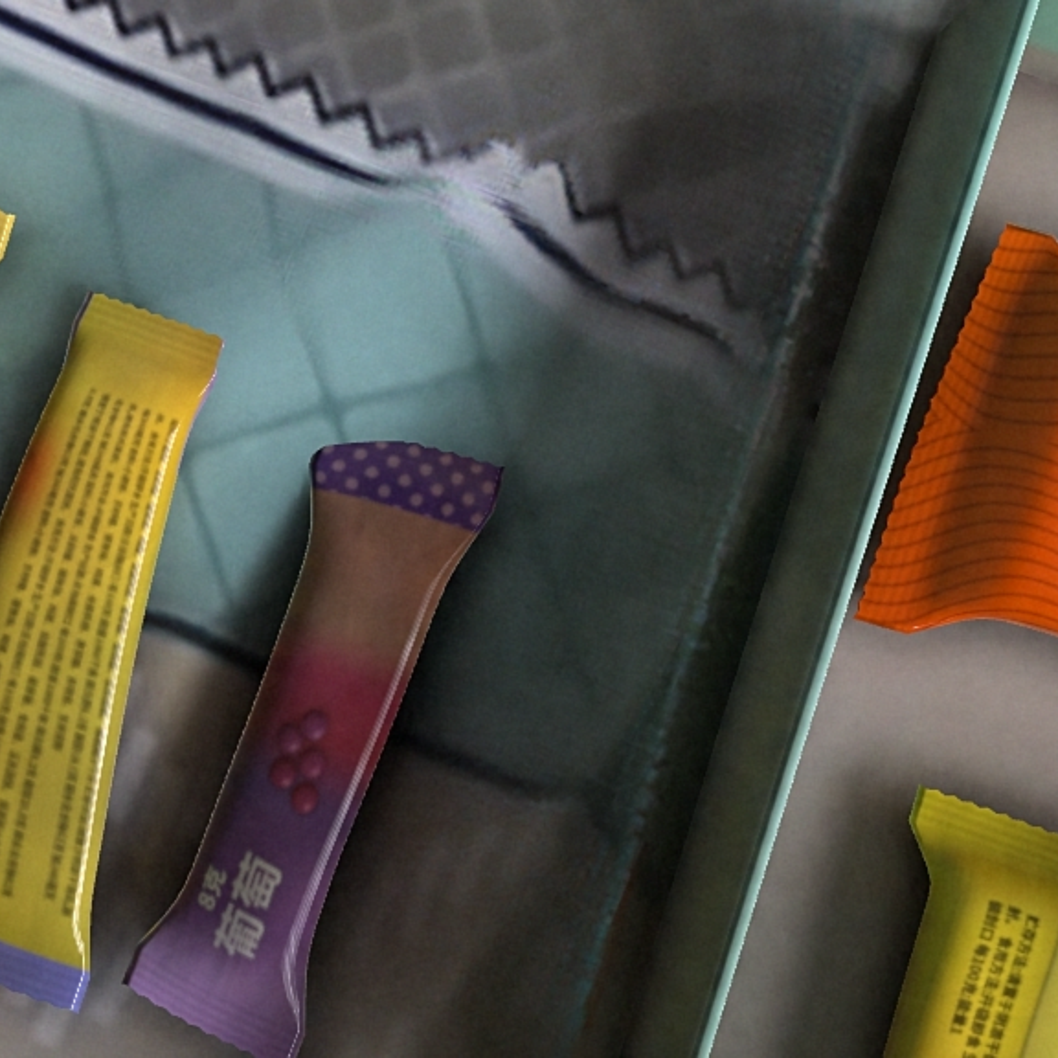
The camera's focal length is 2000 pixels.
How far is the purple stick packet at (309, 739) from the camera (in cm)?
31.3
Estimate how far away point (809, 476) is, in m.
0.314
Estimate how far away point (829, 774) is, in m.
0.319
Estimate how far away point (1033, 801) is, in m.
0.320
